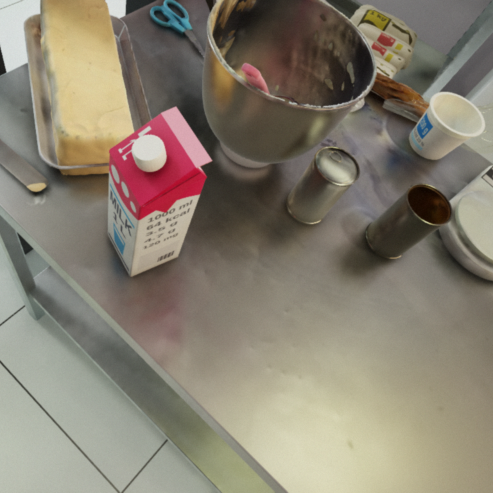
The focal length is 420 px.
[request] Along whichever side is longest, how long is the silver tin can seen at (330, 181), in meters? Leave out the unit.
[reply] 0.121
[request] Is the open tin can seen at (388, 233) small enough across to fit a 0.1 metres opening? True or false?
[reply] True
[request] Judging by the image, how wide do you think the silver tin can seen at (330, 181) is, in meters? Leave out the unit.
[reply] 0.063
